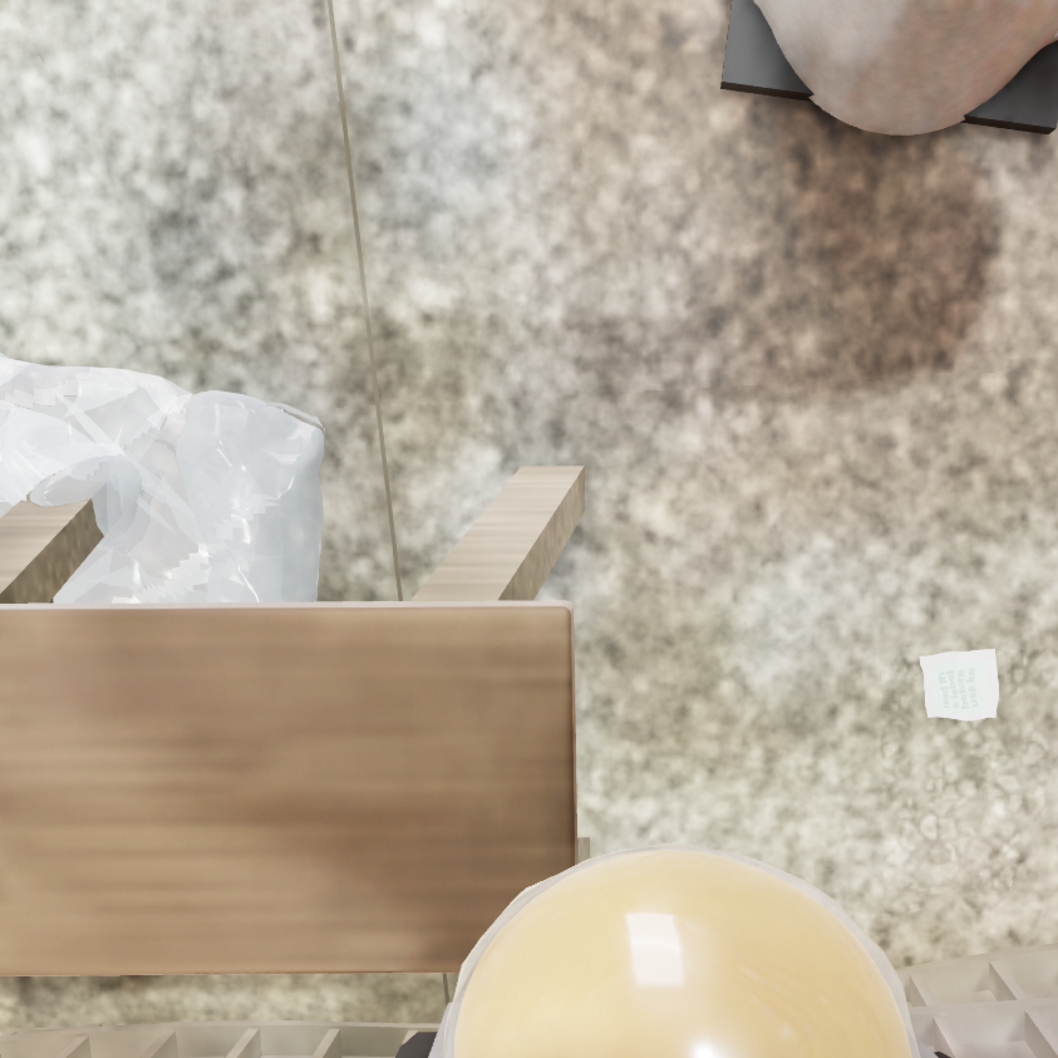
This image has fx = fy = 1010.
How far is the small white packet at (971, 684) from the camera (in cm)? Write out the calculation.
Physical size: about 4.0 cm
Opposite edges: (925, 689), (997, 682)
Size in pixels = sqrt((997 - 925)^2 + (689 - 682)^2) = 72 px
Distance = focal length * physical size / size in pixels = 1010 * 4.0 / 72 = 56.1 cm
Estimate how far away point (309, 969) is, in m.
0.363
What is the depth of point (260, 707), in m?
0.348
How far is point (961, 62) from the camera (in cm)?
45.6
